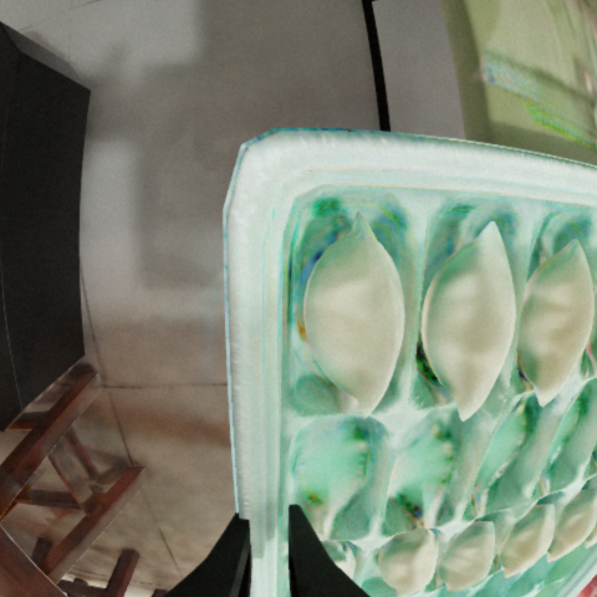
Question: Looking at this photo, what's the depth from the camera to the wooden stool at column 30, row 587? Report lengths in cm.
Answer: 26.9

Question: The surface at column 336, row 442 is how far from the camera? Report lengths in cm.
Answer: 11.6

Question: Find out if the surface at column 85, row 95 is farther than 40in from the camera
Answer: Nope

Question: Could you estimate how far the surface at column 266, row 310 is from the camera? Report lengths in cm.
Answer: 7.7

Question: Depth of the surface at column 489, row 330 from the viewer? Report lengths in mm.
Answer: 84

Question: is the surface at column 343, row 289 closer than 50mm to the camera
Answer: Nope

